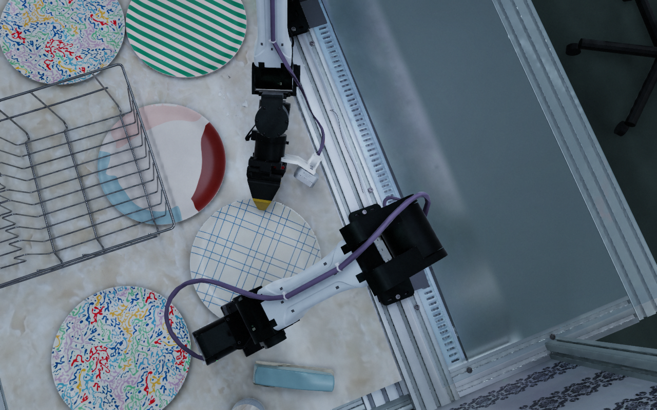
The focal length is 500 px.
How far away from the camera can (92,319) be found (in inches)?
37.64

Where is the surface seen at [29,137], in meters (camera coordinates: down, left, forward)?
(-0.137, 0.603, 1.013)

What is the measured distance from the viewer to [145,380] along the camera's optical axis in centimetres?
94.3

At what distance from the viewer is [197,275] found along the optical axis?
97.0 cm

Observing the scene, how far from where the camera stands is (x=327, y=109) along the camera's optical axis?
1077mm

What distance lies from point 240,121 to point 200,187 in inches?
6.43

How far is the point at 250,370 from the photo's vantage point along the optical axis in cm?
96.6

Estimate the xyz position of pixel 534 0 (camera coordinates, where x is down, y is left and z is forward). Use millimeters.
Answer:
(-839, -841, 2058)

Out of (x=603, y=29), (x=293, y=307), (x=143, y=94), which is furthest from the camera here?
(x=603, y=29)

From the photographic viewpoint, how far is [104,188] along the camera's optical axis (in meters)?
1.000

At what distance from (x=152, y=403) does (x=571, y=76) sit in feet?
6.236

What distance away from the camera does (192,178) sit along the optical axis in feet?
3.350

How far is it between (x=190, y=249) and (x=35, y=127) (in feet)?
1.327

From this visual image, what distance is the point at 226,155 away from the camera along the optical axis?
104.1cm

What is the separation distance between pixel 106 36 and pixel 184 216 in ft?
1.397

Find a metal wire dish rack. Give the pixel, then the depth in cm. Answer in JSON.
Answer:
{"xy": [23, 93], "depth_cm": 90.7}

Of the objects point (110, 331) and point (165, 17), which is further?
point (165, 17)

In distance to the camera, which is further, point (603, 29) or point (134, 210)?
point (603, 29)
